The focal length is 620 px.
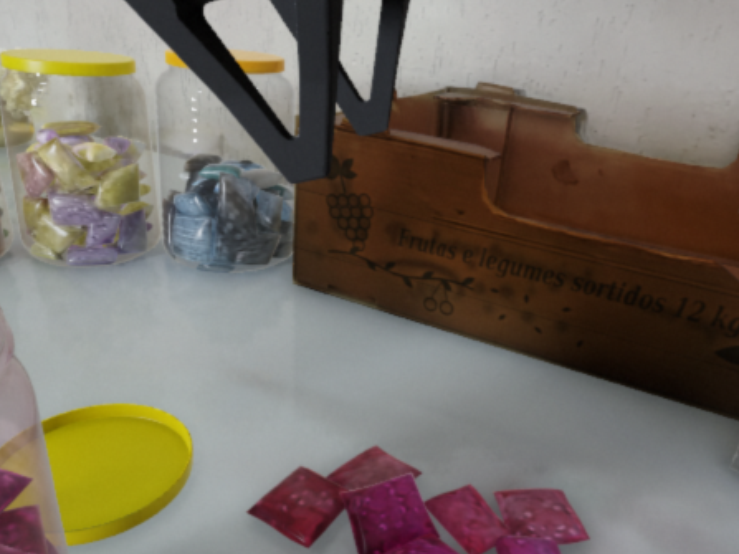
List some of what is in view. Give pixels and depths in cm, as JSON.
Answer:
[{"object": "red packet", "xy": [483, 533], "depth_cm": 33.8}]

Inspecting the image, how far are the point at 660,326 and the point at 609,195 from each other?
1.307 ft

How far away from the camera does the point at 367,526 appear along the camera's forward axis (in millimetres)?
337

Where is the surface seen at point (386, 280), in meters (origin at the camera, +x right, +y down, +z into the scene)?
(0.017, 0.003, 0.592)

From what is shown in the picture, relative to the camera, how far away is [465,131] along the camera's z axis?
0.89 meters

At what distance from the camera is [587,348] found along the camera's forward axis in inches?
20.07

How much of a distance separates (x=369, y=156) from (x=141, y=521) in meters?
0.34

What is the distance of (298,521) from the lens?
1.116 ft

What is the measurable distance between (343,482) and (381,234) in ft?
0.86

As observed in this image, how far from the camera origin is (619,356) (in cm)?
49.8

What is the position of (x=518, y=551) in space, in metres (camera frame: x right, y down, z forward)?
(0.080, 0.147, 0.326)

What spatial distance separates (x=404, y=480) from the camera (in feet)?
1.19

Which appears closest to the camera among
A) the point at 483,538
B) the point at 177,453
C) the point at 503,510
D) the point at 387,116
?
the point at 387,116

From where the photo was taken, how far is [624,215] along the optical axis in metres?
0.83

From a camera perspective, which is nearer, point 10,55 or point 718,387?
point 718,387

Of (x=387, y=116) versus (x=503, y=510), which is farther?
(x=503, y=510)

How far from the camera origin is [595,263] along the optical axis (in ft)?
1.60

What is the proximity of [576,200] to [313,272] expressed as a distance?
42.1 cm
